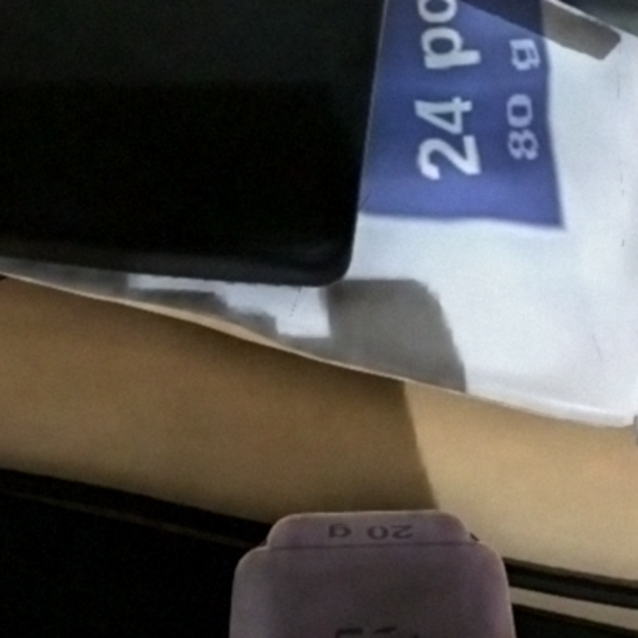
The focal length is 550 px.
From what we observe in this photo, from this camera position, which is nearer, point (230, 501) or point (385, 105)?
point (230, 501)

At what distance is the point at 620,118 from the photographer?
0.454 ft

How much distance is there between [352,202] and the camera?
0.322 ft

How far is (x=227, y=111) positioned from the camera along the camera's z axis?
10.8cm

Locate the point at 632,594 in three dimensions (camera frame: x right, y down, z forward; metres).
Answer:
(0.062, 0.054, 0.104)

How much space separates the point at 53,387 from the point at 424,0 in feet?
0.473

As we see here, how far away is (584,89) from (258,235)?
0.336 feet

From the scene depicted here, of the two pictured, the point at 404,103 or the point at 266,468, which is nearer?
the point at 266,468

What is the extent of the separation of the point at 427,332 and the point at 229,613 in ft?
0.219

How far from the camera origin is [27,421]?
0.129 metres

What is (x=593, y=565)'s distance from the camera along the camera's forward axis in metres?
0.111

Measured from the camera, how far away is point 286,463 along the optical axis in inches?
4.84

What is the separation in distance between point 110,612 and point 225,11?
0.124m

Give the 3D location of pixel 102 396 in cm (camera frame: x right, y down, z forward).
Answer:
(-5.1, 1.9, 13.2)

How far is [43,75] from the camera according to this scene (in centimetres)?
11.3

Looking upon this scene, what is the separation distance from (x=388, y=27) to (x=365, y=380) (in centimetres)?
9.8

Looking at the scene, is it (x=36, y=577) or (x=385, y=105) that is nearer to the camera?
(x=36, y=577)

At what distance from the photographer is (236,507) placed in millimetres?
118

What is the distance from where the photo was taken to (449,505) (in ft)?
0.386

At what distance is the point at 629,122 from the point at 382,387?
0.292ft

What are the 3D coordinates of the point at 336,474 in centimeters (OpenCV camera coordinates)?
(0.4, 3.5, 12.2)
